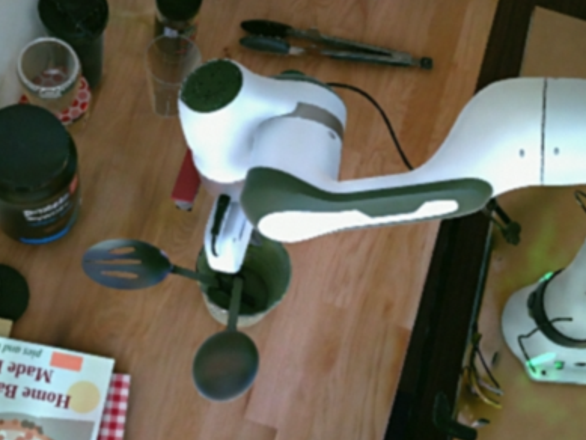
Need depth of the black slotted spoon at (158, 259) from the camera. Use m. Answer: 1.24
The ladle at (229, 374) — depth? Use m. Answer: 1.19
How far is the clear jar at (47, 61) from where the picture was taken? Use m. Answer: 1.42
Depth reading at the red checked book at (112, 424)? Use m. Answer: 1.38
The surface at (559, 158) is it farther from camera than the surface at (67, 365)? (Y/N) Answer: N.
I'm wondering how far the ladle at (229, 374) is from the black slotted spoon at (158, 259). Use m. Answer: 0.17
